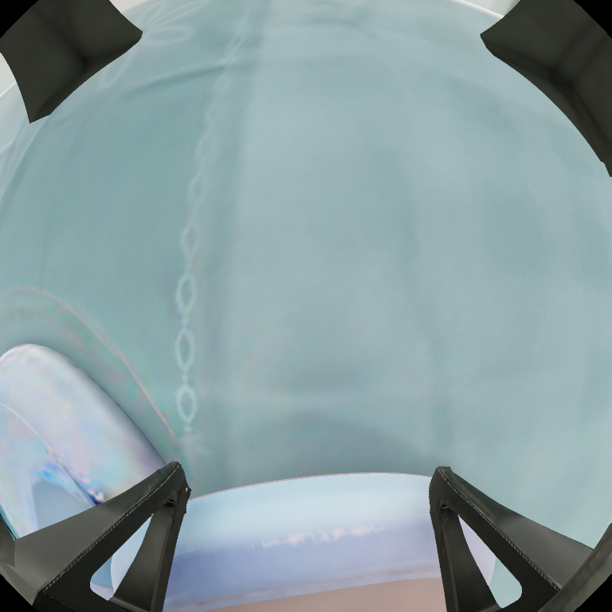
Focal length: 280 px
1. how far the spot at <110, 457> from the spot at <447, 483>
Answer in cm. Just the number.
14.8
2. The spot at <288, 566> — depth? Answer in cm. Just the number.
6.6
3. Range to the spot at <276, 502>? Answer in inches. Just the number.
3.4
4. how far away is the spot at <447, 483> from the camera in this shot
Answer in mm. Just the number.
71
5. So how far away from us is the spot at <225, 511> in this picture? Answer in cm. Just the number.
8.3
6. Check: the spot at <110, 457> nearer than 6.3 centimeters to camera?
No.
